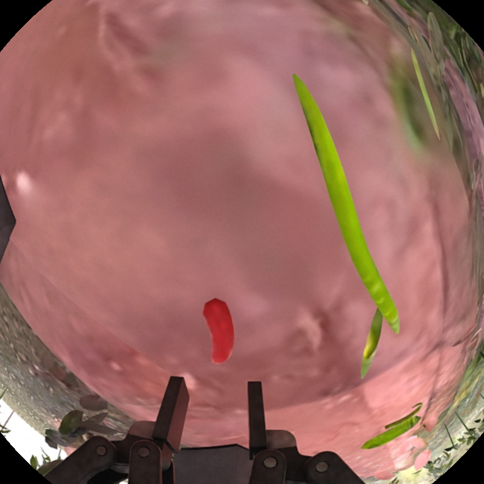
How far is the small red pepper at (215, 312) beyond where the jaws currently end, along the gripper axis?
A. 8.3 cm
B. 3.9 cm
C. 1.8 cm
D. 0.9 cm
B
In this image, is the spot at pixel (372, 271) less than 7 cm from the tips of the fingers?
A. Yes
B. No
B
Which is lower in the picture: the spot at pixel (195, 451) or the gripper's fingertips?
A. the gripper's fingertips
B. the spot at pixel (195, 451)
B
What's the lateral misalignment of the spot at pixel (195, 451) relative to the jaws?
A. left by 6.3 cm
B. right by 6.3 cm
A
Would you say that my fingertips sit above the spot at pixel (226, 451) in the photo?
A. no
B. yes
B
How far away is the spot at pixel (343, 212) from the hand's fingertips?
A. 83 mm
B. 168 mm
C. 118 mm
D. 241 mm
C
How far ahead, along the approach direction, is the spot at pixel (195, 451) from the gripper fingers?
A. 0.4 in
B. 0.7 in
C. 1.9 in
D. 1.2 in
C
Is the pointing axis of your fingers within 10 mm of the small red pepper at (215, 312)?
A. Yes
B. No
B
